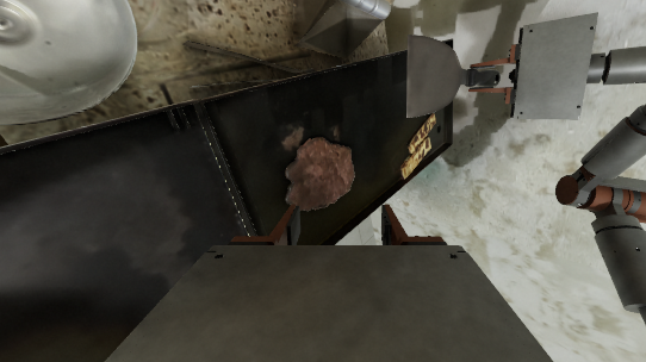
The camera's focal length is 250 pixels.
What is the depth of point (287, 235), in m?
0.182
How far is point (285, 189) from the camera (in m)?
0.358
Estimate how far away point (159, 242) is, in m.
0.253
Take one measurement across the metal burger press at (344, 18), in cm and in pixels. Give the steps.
Physical size ≈ 14.4 cm
Endpoints: (293, 3), (376, 28)
Size in the image = √((376 - 293)² + (28 - 3)²) = 87 px
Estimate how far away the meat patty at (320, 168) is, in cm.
40.6
